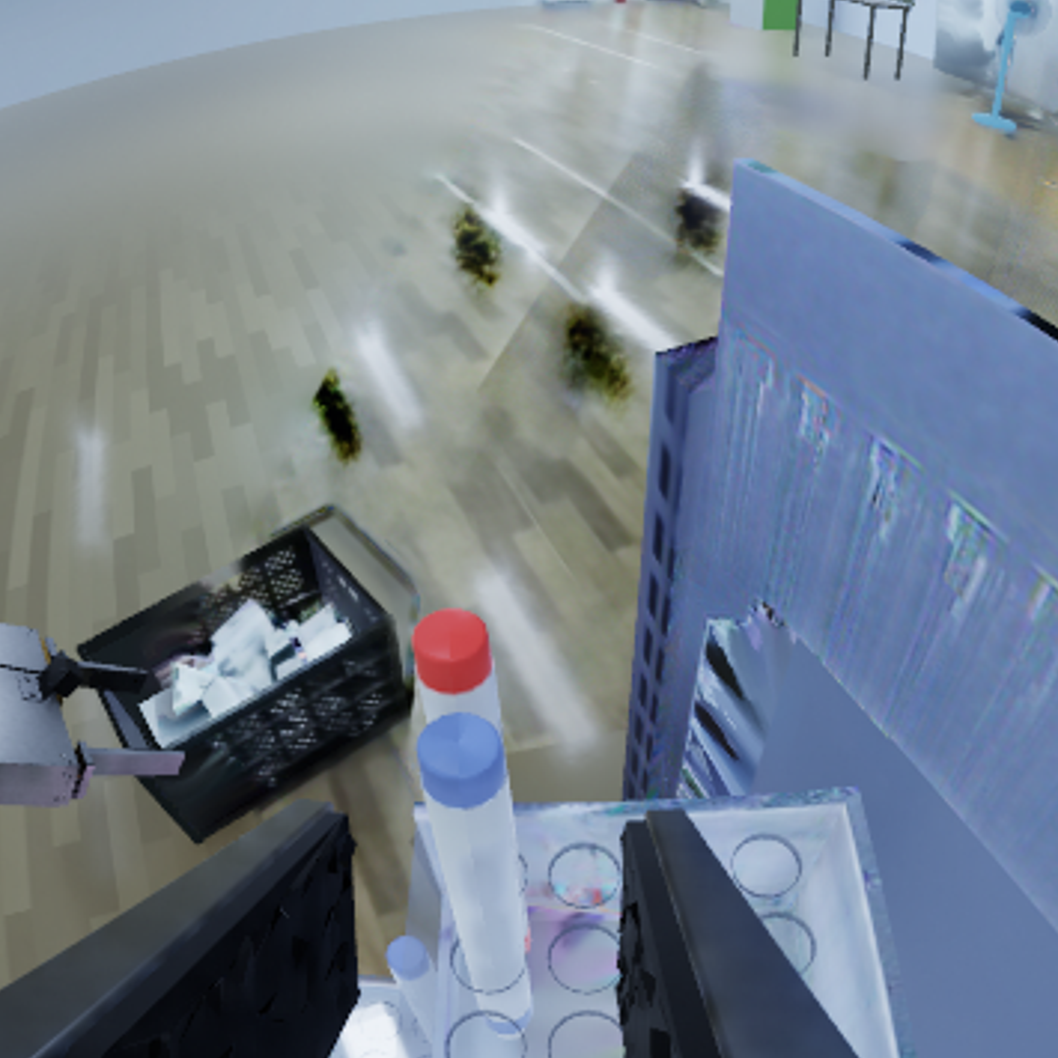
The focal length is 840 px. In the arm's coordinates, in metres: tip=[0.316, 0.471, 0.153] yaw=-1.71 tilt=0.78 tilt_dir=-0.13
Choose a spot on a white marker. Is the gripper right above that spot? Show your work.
White marker: pixel (490, 928)
Where the gripper would land: (522, 1045)
Offset right in the picture ≈ -0.004 m
Offset up in the picture ≈ 0.014 m
Picture right, in the arm's axes = (cos(yaw), sin(yaw)) = (cos(-1.71), sin(-1.71)) = (-0.139, -0.990)
Picture up, in the arm's axes = (-sin(yaw), cos(yaw)) = (0.990, -0.139)
Move = offset right * picture right + offset up * picture up = -0.004 * (-0.139, -0.990) + 0.014 * (0.990, -0.139) = (0.014, 0.002) m
Goal = tip + move = (0.316, 0.471) + (0.014, 0.002) = (0.330, 0.473) m
Length of the move = sqrt(0.014^2 + 0.002^2) = 0.014 m
Lined up (within 0.02 m)? 0.014 < 0.02, so yes
